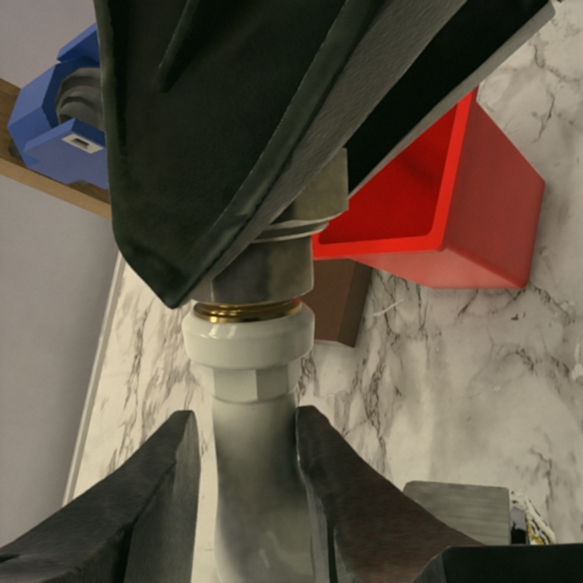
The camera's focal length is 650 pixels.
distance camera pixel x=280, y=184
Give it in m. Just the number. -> 0.093
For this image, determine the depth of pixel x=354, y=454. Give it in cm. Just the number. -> 10.8
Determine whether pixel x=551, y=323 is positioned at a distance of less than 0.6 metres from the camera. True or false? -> True
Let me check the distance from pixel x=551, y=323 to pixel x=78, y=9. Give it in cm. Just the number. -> 70.3
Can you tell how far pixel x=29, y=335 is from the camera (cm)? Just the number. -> 68.2
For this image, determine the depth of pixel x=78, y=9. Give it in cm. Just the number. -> 79.1
